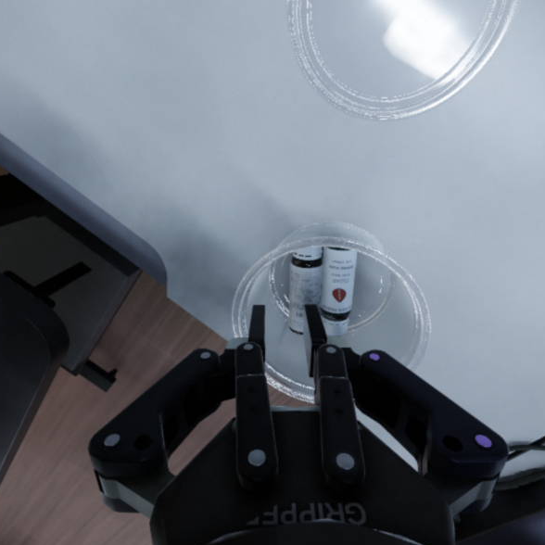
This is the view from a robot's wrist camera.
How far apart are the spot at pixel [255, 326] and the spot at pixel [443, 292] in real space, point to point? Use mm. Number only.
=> 162
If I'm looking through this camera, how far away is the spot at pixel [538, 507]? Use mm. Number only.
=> 289
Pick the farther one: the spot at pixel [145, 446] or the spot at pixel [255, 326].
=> spot at pixel [255, 326]
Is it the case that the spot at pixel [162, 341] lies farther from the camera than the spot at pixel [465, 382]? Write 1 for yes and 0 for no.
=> 1
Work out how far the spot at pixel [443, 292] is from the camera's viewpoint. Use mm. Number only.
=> 257
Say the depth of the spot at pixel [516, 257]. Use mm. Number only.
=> 236
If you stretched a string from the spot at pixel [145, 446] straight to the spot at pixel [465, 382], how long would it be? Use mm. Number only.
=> 269
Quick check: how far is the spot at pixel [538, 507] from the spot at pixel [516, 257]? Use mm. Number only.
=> 220
